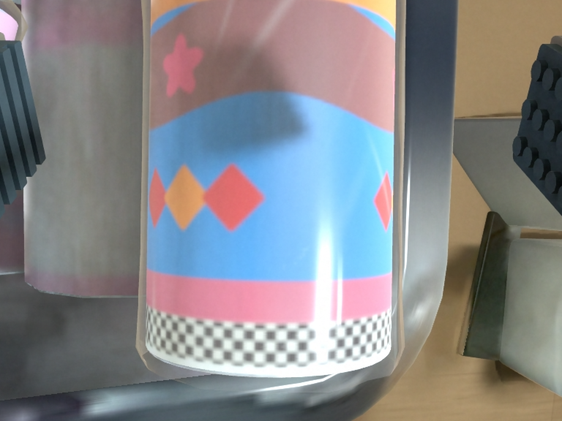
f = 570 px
Input: How far does the patterned cylinder near <309, 227> lie from the point of view of this shot? Don't use digits.
Output: Twelve centimetres.
Input: How far does the spot at <39, 243> lie from the point of view of this shot? Don't use digits.
Output: Eighteen centimetres.
Input: How far does the spot at <544, 161> lie from the point of view of this shot? Don't use digits.
Output: Eight centimetres.
Input: How far does the spot at <67, 357> lie from the point of view of this shot? Don't use digits.
Output: Seventeen centimetres.
Input: How far does the spot at <408, 127> lie from the point of view of this shot? Don't use digits.
Output: Eighteen centimetres.
Input: How far does the spot at <416, 158> lie from the point of view of this shot? Don't use digits.
Output: Eighteen centimetres.
Input: What's the length of the vector from the spot at <130, 332> to the patterned cylinder near <309, 227>? Don't use digits.
Output: Ten centimetres.
Input: How far back from the lens is the spot at <427, 228>? Don't use digits.
Output: Nineteen centimetres.
